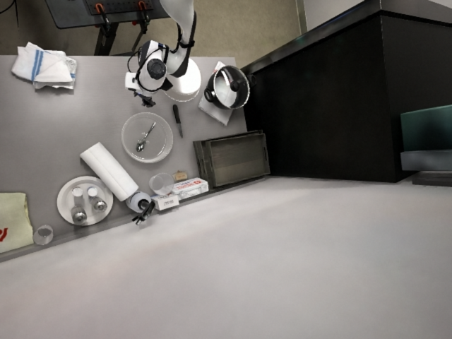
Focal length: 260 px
Tip to tip, the white paper towel roll located at x=118, y=178 measures about 0.9 ft.
Measured across, the white paper towel roll located at x=118, y=178 comes to 0.3 ft.
The clear plastic cup located at x=164, y=181 measures 0.4 ft across.
